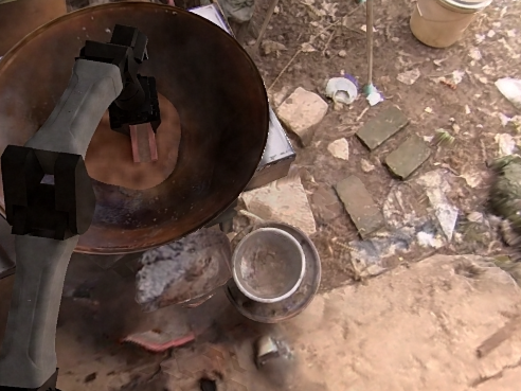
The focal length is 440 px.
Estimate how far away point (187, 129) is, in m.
0.974
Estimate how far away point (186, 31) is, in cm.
95.7
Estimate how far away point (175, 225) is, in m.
0.797
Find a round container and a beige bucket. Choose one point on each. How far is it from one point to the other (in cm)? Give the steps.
Round container: at (268, 252), depth ≈ 125.7 cm
Beige bucket: at (435, 10), depth ≈ 197.3 cm
Offset across the image ≈ 112.3 cm
Depth offset = 197.3 - 125.7 = 71.6 cm
Straight-line distance = √(offset across the image² + depth offset²) = √(112.3² + 71.6²) = 133.2 cm
